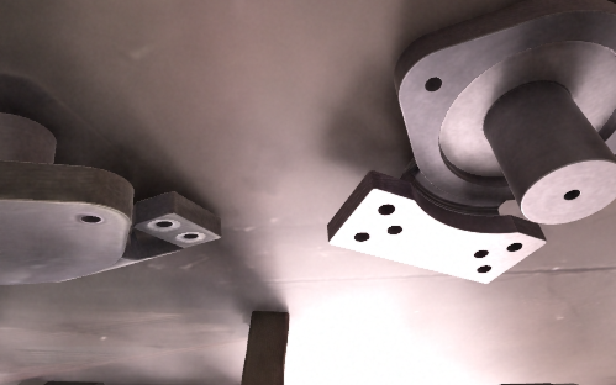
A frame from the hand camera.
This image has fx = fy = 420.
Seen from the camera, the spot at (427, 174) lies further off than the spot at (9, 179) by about 92 mm.
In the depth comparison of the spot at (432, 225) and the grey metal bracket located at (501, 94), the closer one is the grey metal bracket located at (501, 94).
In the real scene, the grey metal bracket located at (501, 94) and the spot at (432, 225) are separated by 93 mm, point to point.
